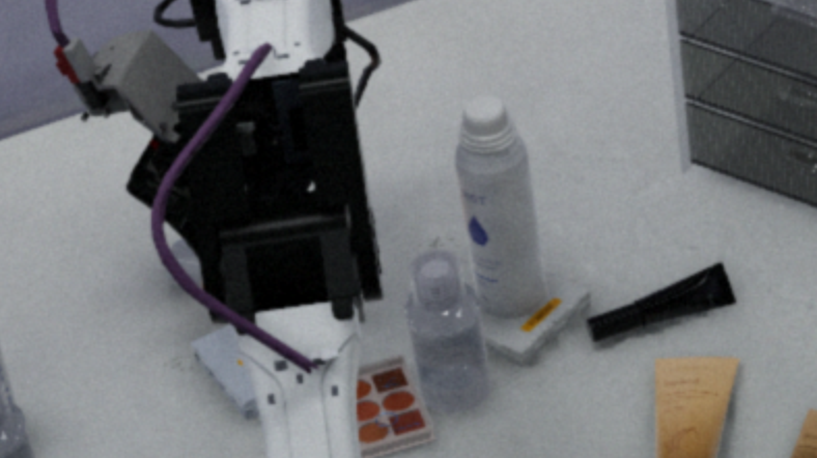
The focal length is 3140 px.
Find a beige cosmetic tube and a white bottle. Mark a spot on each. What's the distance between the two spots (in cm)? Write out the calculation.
Beige cosmetic tube: pixel (677, 419), depth ≈ 186.9 cm
White bottle: pixel (494, 204), depth ≈ 190.7 cm
Offset in the image plane ≈ 16.9 cm
Depth offset = 190.7 - 186.9 = 3.8 cm
Straight-line distance = √(offset in the image plane² + depth offset²) = √(16.9² + 3.8²) = 17.3 cm
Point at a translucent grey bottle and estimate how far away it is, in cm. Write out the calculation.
Location: (459, 367)
Edges: (412, 356), (484, 343)
Apparent span = √((484 - 412)² + (356 - 343)²) = 73 px
Actual span ≈ 4.4 cm
Distance = focal length × actual span / apparent span = 3140 × 4.4 / 73 = 189.3 cm
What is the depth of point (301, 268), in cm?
161.7
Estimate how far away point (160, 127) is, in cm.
194.0
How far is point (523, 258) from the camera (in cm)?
194.0
